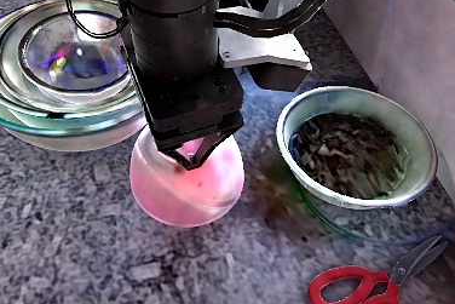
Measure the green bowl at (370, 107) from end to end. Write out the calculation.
True span ≈ 18.5 cm
Edges: (279, 147), (435, 147)
Span in pixels = 435 - 279 = 156 px
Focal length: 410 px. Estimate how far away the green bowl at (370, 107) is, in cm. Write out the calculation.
Depth = focal length × true span / span in pixels = 410 × 18.5 / 156 = 48.6 cm
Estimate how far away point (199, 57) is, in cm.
26.2
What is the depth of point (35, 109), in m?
0.438
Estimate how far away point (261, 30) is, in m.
0.234
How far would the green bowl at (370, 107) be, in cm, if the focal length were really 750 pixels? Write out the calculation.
Depth = focal length × true span / span in pixels = 750 × 18.5 / 156 = 88.9 cm
